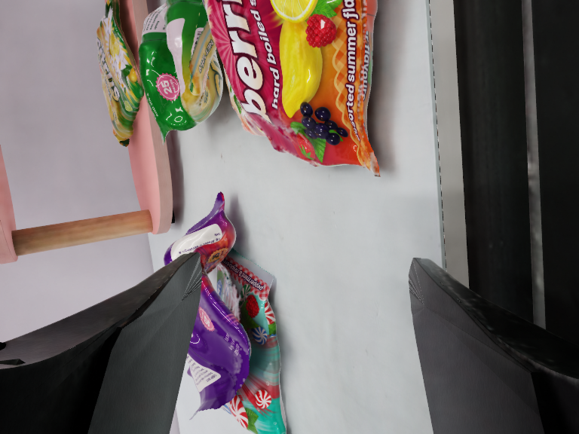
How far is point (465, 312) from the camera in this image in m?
0.100

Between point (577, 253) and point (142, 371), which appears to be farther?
point (577, 253)

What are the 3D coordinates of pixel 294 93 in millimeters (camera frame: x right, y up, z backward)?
(2, 54, -205)

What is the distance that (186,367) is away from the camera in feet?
2.314

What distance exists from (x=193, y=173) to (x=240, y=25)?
0.918 feet

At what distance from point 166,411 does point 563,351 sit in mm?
96

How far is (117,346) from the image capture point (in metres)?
0.089

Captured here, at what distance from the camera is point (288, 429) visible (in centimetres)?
36.5

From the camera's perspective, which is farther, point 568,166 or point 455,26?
point 455,26

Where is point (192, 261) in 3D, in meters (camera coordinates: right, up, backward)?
(-0.030, -0.013, -0.143)

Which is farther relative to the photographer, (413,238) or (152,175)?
(152,175)

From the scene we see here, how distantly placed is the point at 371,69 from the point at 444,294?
0.113 meters

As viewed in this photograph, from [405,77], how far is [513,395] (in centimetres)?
13.7

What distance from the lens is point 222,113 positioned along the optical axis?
37.7cm

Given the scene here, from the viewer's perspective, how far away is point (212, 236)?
369mm

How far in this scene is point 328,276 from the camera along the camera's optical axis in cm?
26.6

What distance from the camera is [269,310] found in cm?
34.0
